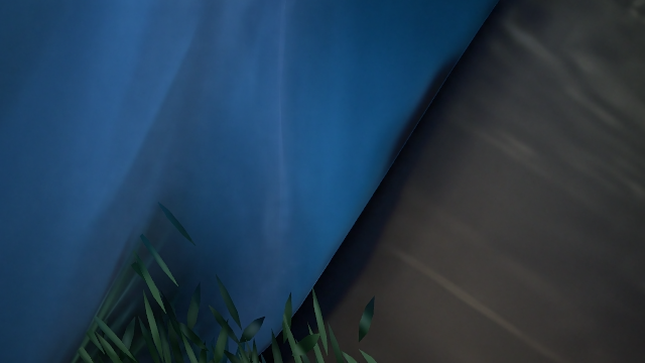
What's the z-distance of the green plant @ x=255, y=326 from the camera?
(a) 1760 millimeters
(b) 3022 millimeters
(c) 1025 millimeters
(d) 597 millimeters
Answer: (d)
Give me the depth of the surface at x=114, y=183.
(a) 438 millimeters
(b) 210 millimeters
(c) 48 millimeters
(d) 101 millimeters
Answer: (a)
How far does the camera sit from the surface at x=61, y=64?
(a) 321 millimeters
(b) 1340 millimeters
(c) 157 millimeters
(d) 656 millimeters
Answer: (a)
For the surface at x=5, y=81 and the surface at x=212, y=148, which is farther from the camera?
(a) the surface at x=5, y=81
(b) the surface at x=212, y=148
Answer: (b)
